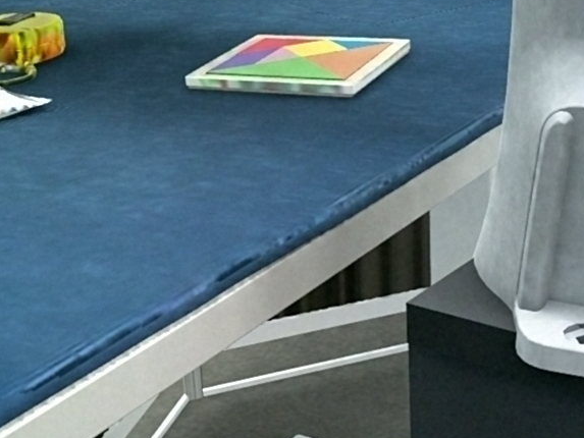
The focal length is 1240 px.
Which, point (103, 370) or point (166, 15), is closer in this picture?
point (103, 370)

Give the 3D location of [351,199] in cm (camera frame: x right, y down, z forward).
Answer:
(3.0, -1.0, 62.4)

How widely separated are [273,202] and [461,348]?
0.611 ft

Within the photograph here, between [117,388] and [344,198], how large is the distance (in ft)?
0.583

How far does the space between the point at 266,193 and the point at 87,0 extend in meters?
0.568

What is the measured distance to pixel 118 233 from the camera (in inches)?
23.54

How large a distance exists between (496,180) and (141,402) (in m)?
0.171

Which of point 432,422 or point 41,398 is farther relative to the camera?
point 432,422

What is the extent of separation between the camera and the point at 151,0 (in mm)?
1124

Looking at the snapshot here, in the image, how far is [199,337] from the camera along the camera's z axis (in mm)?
538

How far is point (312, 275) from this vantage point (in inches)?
23.90

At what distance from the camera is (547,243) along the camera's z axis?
0.439 metres

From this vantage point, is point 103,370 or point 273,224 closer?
point 103,370

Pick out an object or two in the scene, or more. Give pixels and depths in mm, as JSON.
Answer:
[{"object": "yellow tape measure", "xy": [40, 34], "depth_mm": 923}, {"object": "orange triangle tile", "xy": [340, 61], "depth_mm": 841}, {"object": "green triangle tile", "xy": [298, 70], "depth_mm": 826}, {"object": "tangram puzzle tray", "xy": [199, 76], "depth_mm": 829}]

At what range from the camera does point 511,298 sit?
0.461 meters

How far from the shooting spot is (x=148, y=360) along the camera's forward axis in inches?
20.13

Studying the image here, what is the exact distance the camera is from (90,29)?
1.030 metres

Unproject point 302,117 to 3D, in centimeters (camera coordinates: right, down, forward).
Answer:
(0.6, -6.2, 75.7)
